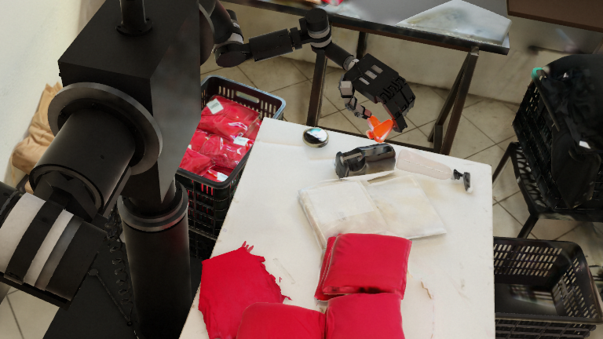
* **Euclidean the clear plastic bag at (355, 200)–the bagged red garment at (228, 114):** 0.9 m
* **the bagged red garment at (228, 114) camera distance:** 2.6 m
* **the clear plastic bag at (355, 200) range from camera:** 1.8 m
